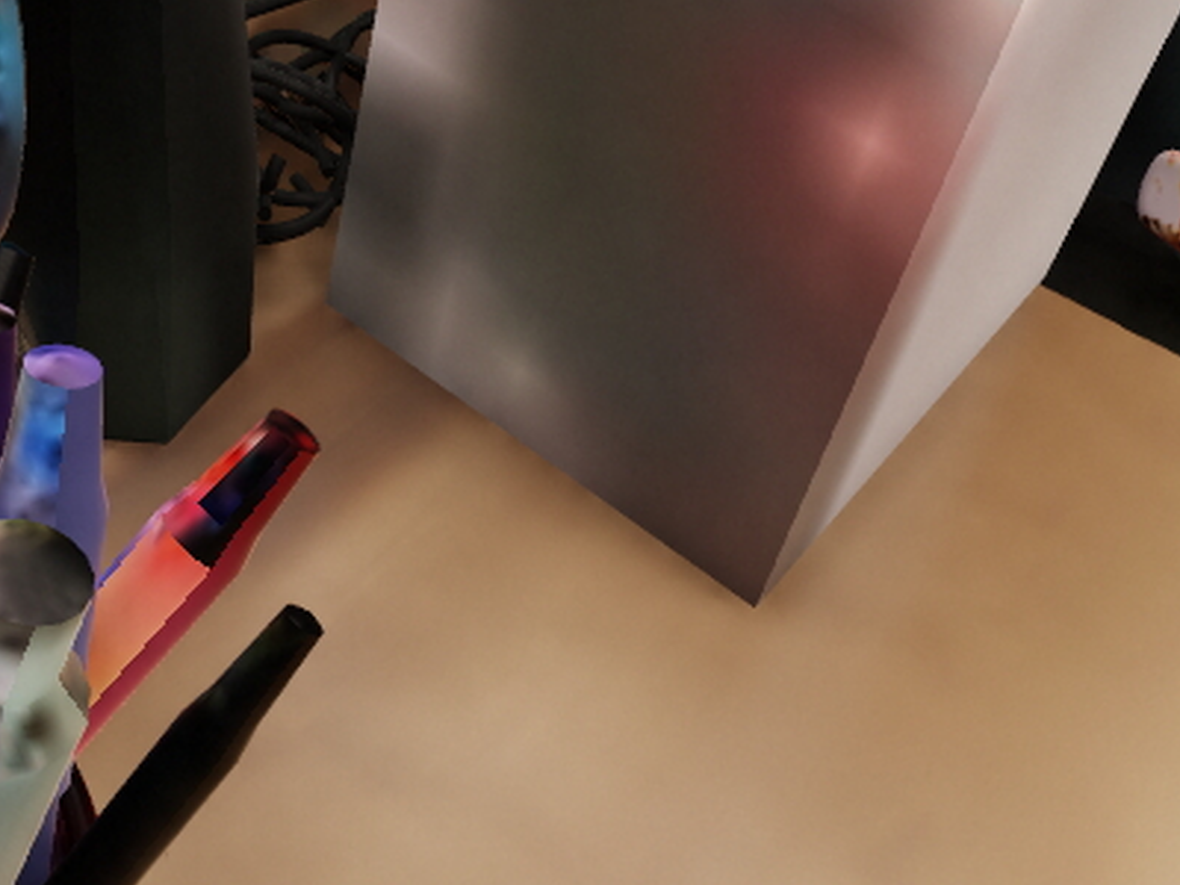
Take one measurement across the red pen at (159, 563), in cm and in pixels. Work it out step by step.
True size ≈ 1.0 cm
Endpoints: (132, 540), (208, 607)
Size in the image = √((208 − 132)² + (607 − 540)²) = 101 px
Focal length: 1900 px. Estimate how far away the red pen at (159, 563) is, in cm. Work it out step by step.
Depth = focal length × true size ÷ size in the image = 1900 × 1.0 ÷ 101 = 18.8 cm
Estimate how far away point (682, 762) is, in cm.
33.7
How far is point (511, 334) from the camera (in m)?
0.376
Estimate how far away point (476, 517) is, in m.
0.371
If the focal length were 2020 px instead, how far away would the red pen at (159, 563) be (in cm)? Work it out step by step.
Depth = focal length × true size ÷ size in the image = 2020 × 1.0 ÷ 101 = 20.0 cm
